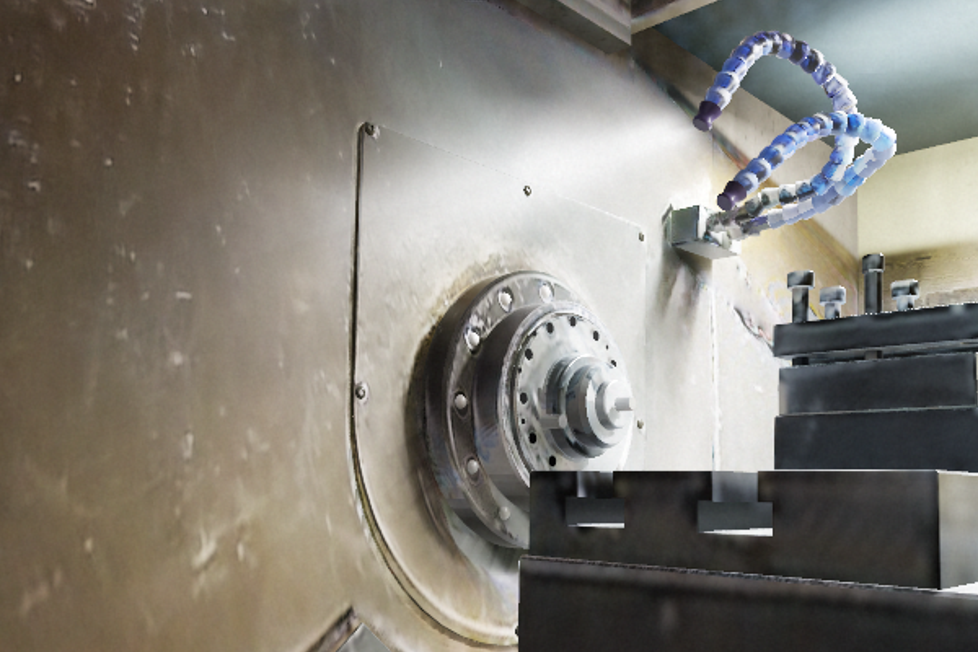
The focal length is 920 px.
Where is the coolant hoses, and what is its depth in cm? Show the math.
Pixel: (745, 220)
Opposite edges: (671, 240), (782, 215)
Apparent span = sqrt((782 - 671)**2 + (240 - 215)**2) = 114 px
Physical span ~ 9.6 cm
Distance = focal length * physical span / apparent span = 920 * 9.6 / 114 = 77.5 cm
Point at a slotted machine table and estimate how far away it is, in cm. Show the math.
Pixel: (957, 507)
Opposite edges: (843, 469), (843, 581)
Apparent span = 581 - 469 = 112 px
Physical span ~ 2.9 cm
Distance = focal length * physical span / apparent span = 920 * 2.9 / 112 = 23.8 cm
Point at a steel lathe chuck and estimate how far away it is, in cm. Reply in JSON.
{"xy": [553, 362], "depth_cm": 61.2}
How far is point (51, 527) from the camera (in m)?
0.427
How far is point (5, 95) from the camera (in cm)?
41.9
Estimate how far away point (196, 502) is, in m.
0.480
